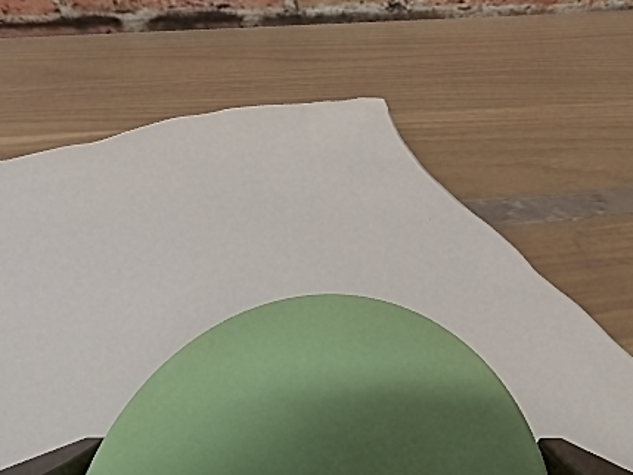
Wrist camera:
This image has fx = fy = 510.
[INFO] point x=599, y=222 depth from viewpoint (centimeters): 22.9
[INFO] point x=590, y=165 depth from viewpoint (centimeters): 25.9
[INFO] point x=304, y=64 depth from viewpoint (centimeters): 37.3
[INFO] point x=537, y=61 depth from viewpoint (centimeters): 35.4
